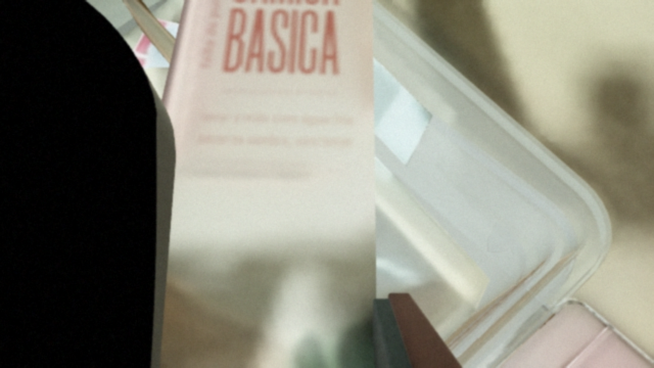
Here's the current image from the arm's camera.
> Which horizontal and vertical shift centers the end effector on the clear bin at column 451, row 346?
Right 2.7 inches, down 2.1 inches
> How far does the camera sit from the clear bin at column 451, row 346?
11.0 inches
